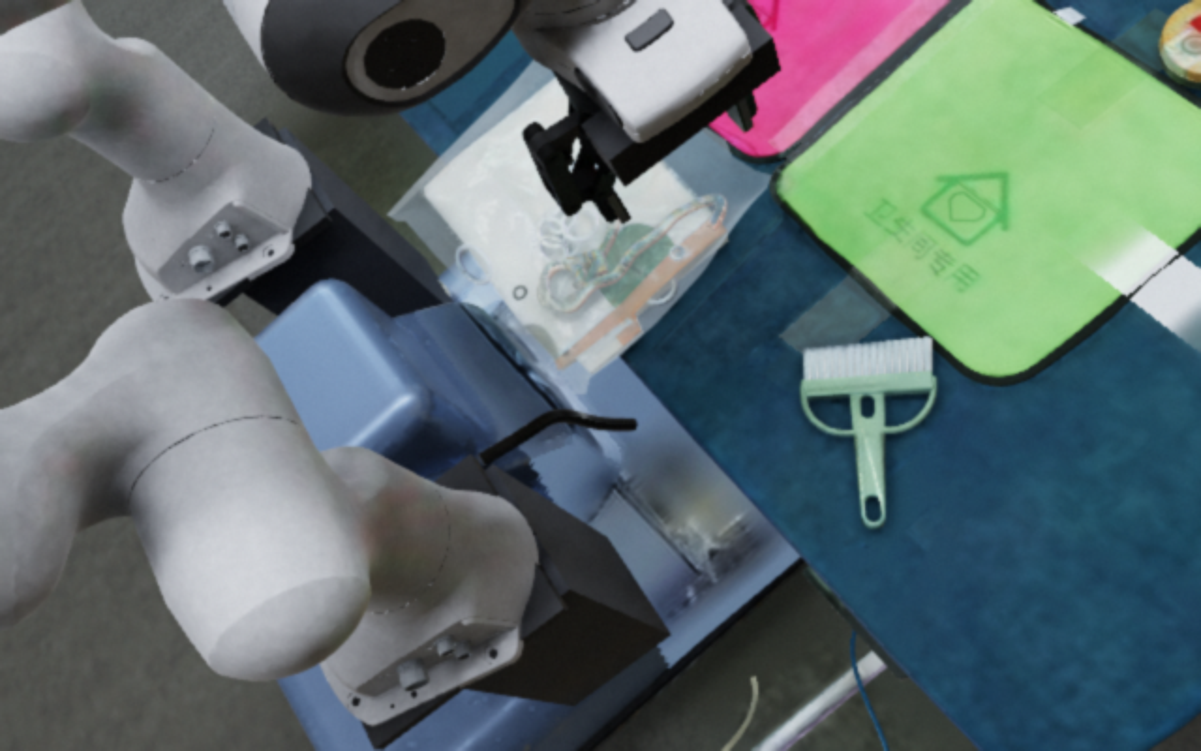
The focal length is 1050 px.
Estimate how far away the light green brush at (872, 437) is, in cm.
86.8
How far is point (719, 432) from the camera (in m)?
0.904
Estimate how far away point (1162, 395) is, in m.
0.801
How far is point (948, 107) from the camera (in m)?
0.932
